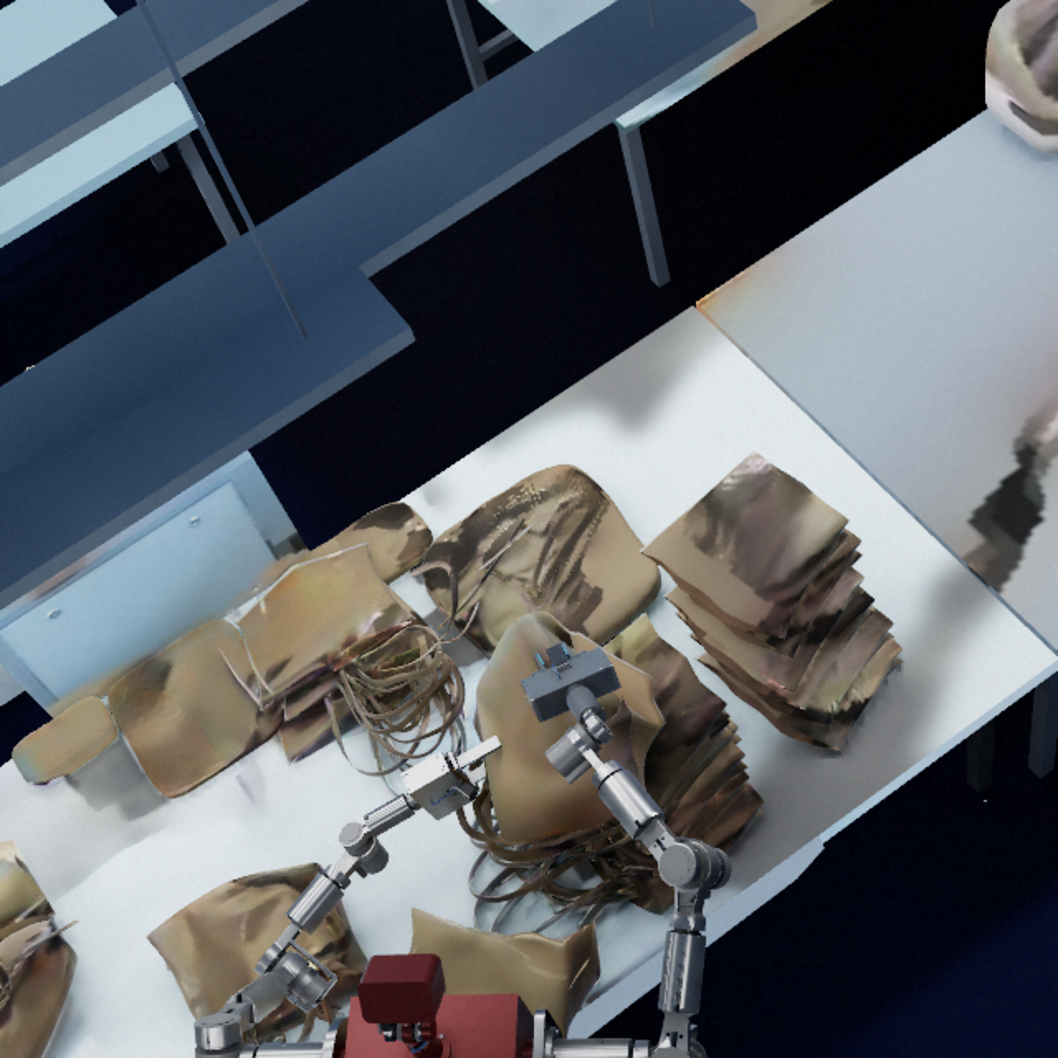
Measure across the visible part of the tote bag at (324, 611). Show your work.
Physical span ≈ 32.1 cm
Opposite edges: (249, 658), (380, 577)
Span in pixels = √((380 - 249)² + (658 - 577)²) = 154 px
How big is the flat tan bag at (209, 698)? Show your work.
Physical span ≈ 29.6 cm
Opposite edges: (133, 750), (254, 669)
Span in pixels = √((254 - 133)² + (750 - 669)²) = 146 px
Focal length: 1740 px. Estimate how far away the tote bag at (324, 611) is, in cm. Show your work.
Distance = focal length · physical span / span in pixels = 1740 · 32.1 / 154 = 362.7 cm
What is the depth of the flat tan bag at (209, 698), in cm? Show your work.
Distance = focal length · physical span / span in pixels = 1740 · 29.6 / 146 = 352.8 cm
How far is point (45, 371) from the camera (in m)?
2.104
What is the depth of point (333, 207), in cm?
215.4
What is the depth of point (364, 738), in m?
3.547
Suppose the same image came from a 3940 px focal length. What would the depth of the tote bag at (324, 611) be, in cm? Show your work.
Distance = focal length · physical span / span in pixels = 3940 · 32.1 / 154 = 821.3 cm
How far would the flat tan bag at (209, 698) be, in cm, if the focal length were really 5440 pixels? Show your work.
Distance = focal length · physical span / span in pixels = 5440 · 29.6 / 146 = 1102.9 cm
